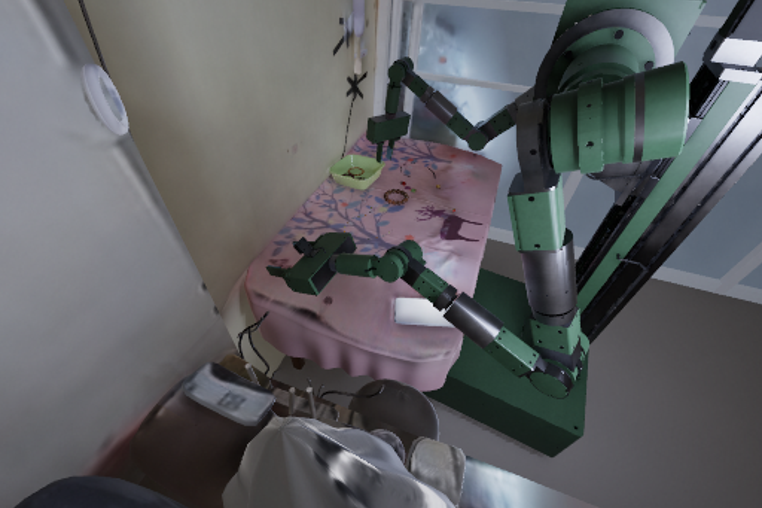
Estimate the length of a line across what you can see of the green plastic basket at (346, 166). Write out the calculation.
True span ≈ 18.0 cm
Edges: (335, 165), (377, 177)
Apparent span = √((377 - 335)² + (177 - 165)²) = 44 px
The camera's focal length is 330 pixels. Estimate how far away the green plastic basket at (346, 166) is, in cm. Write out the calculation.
Distance from the camera = focal length · true span / apparent span = 330 · 18.0 / 44 = 135.0 cm
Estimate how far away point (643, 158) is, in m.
0.33
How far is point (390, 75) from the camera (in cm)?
101.4
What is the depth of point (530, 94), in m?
0.96
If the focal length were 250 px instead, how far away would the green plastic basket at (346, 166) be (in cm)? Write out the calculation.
Distance from the camera = focal length · true span / apparent span = 250 · 18.0 / 44 = 102.3 cm
